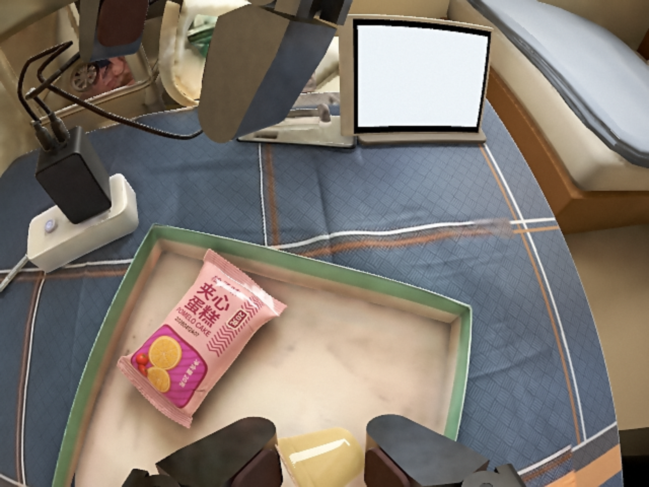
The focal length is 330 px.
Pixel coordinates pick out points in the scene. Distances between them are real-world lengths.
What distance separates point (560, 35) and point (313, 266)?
67.56 inches

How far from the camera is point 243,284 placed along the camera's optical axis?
0.212 meters

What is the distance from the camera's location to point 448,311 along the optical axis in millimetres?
204

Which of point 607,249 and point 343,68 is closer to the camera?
point 343,68

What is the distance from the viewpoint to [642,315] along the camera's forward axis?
36.92 inches

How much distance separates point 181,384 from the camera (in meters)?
0.165

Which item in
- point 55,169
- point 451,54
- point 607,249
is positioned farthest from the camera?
point 607,249

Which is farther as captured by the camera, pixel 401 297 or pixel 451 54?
pixel 451 54

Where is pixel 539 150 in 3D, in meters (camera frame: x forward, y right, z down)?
(1.013, 0.813, -0.350)

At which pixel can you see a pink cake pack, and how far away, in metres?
(182, 347), 0.173 metres

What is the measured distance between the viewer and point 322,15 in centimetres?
9.7

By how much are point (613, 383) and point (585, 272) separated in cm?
47.1

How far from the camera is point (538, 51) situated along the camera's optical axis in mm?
909

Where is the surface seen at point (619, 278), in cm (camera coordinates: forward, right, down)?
(102.7, 130.7, 15.5)

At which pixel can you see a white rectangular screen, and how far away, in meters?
[432, 65], 0.255 meters

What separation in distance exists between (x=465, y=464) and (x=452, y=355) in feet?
0.358

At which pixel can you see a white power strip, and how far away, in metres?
(48, 238), 0.216 metres

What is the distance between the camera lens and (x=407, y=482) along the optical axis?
91 mm

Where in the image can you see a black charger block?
[72,176]

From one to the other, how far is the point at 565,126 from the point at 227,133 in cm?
119.9

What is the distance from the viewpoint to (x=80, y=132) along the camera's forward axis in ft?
0.617
